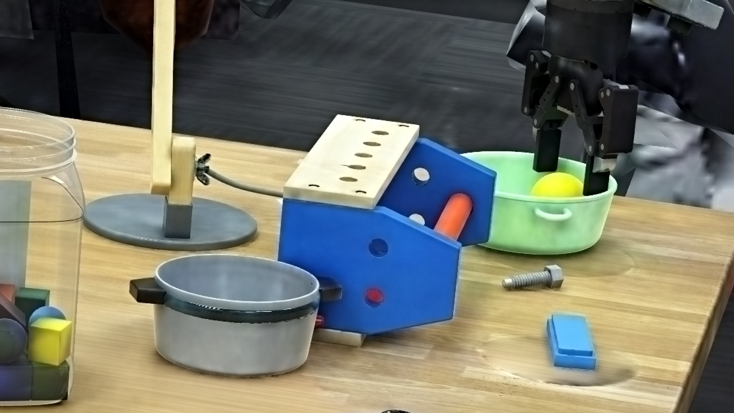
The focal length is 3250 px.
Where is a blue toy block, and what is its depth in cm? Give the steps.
Position in the image: (566, 348)
Endpoints: (549, 346), (591, 338)
Span in the image = √((591 − 549)² + (346 − 338)²) = 43 px
True span ≈ 3.3 cm
Depth = focal length × true span / span in the image = 3250 × 3.3 / 43 = 249.4 cm
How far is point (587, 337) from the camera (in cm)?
253.4
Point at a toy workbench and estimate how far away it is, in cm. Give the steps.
Position in the image: (380, 193)
Endpoints: (280, 221), (465, 246)
Span in the image = √((465 − 280)² + (246 − 221)²) = 187 px
True span ≈ 14.2 cm
Depth = focal length × true span / span in the image = 3250 × 14.2 / 187 = 246.8 cm
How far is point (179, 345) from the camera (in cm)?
240.3
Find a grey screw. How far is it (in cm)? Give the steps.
Position in the image: (555, 276)
Endpoints: (502, 284), (562, 275)
Span in the image = √((562 − 502)² + (284 − 275)²) = 61 px
True span ≈ 5.3 cm
Depth = focal length × true span / span in the image = 3250 × 5.3 / 61 = 282.4 cm
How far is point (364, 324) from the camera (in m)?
2.493
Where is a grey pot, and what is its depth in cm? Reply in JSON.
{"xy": [236, 337], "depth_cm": 238.6}
